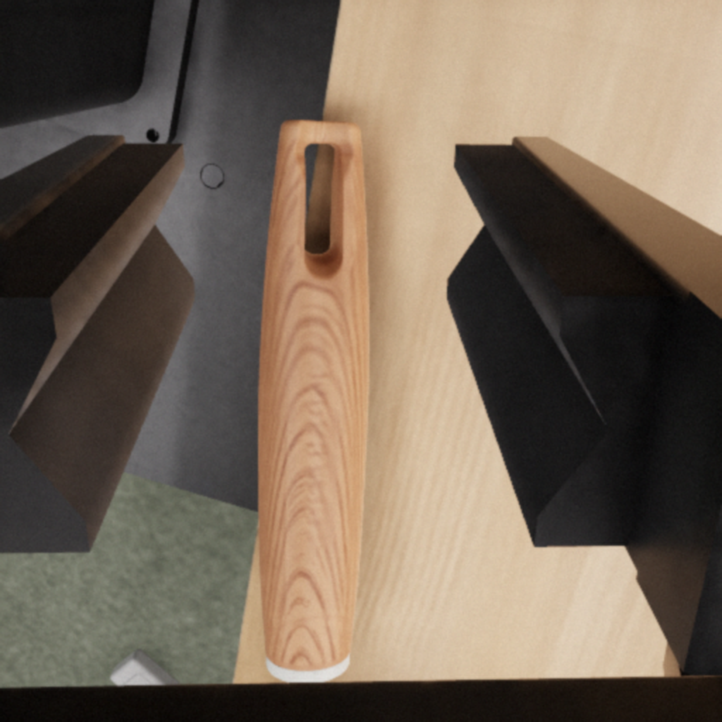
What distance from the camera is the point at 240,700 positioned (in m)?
0.024

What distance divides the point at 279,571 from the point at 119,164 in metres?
0.110

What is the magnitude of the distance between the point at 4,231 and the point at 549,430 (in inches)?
1.86

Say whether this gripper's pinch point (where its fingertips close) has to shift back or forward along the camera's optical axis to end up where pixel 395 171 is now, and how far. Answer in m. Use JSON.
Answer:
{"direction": "forward", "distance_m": 0.062}

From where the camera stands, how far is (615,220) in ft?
0.234

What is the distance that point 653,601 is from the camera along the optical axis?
6.1cm

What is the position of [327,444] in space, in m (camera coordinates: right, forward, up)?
(-0.007, 0.172, -0.017)

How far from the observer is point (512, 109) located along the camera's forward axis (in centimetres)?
16.5

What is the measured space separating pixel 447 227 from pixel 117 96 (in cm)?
26.5

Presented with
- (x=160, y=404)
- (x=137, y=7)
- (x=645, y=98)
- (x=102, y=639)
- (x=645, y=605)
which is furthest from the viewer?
(x=102, y=639)

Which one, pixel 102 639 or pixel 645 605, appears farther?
pixel 102 639

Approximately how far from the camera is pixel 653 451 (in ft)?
0.200

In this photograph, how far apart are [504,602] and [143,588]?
3.077 feet

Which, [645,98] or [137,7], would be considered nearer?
[645,98]

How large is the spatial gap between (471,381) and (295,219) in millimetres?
55

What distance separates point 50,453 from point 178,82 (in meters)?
0.375

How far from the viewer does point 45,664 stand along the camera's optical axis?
1.131m

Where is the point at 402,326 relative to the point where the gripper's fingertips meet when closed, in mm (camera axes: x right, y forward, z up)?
(15, 74, -10)

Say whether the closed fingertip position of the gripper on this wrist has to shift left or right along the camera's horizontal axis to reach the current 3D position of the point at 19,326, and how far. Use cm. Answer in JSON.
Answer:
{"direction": "left", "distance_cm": 1.8}

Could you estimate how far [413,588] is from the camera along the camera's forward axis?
0.690 feet

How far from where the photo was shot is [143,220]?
8.4 centimetres

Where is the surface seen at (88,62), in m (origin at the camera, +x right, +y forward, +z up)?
(-0.111, 0.341, 0.122)

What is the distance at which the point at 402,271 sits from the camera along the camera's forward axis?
0.180 metres

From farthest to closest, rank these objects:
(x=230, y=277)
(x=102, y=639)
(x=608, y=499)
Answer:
(x=102, y=639) > (x=230, y=277) > (x=608, y=499)

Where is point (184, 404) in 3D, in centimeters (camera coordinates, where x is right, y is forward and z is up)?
(-10.2, 48.2, -2.5)

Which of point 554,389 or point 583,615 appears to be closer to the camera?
point 554,389

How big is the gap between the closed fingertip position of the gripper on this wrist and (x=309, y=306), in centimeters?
5.5
